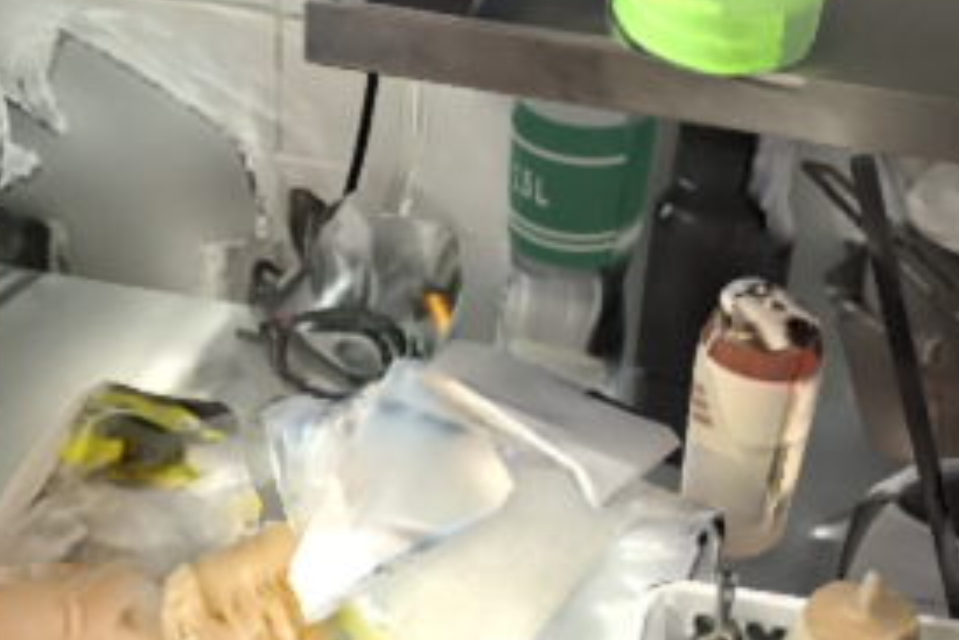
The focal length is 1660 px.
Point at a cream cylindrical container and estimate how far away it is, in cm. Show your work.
Pixel: (761, 393)
Edges: (689, 408), (808, 428)
Apparent span = √((808 − 689)² + (428 − 408)²) = 121 px
True span ≈ 6.9 cm
Distance = focal length × true span / apparent span = 1660 × 6.9 / 121 = 94.7 cm
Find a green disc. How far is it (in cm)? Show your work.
Pixel: (656, 1)
Edges: (605, 1), (821, 1)
Apparent span = 821 − 605 = 216 px
True span ≈ 9.2 cm
Distance = focal length × true span / apparent span = 1660 × 9.2 / 216 = 70.7 cm
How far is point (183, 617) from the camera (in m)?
0.875
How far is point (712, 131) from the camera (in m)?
0.994
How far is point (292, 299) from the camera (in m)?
1.060
